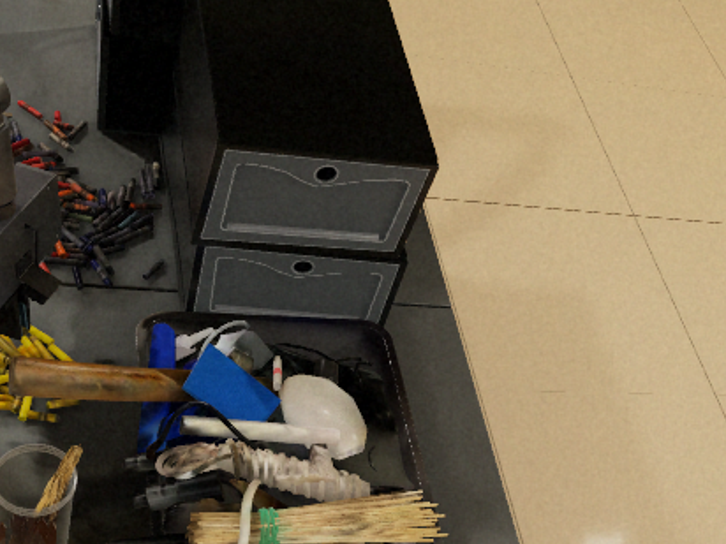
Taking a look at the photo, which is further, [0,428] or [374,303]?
[374,303]

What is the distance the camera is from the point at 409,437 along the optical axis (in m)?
1.211

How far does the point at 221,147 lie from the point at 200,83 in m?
0.151

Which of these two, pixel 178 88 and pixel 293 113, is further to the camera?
pixel 178 88

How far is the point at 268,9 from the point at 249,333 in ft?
1.223

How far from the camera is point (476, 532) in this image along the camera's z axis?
1.216 m

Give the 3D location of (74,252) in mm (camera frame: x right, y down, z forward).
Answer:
(-335, -22, 1346)

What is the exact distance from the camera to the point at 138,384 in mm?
1120

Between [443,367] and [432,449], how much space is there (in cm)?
13.0

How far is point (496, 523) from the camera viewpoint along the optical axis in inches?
48.46

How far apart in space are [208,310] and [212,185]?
7.42 inches

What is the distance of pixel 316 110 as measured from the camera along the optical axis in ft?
3.900

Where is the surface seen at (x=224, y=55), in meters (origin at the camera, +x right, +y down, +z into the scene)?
(-0.145, -0.229, 1.212)

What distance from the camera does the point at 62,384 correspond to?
108.9cm

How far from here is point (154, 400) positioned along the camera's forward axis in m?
1.135

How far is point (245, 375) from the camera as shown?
3.806 ft

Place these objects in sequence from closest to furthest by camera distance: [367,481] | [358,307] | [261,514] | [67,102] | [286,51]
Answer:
[261,514]
[367,481]
[286,51]
[358,307]
[67,102]
